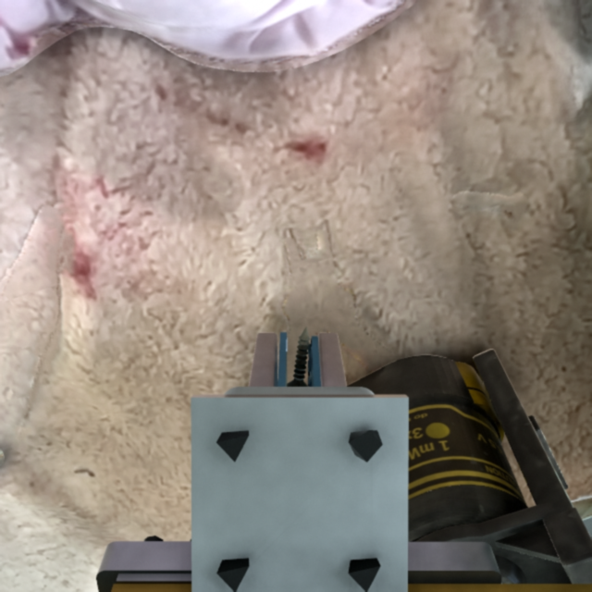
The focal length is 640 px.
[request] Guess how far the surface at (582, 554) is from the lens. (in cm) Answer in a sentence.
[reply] The surface at (582, 554) has a depth from the camera of 17.8 centimetres.
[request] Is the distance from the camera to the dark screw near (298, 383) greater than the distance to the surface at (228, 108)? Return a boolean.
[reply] False
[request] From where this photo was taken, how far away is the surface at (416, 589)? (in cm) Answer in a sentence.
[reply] In camera coordinates, the surface at (416, 589) has a depth of 10.1 centimetres.
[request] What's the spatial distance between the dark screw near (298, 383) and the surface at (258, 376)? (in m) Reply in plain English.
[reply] Straight-line distance, the dark screw near (298, 383) to the surface at (258, 376): 0.027 metres.
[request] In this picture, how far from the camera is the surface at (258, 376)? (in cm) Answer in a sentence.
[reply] Along the camera's viewing axis, the surface at (258, 376) is 17.1 centimetres out.
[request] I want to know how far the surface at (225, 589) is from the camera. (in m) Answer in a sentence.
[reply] The depth of the surface at (225, 589) is 0.079 metres.
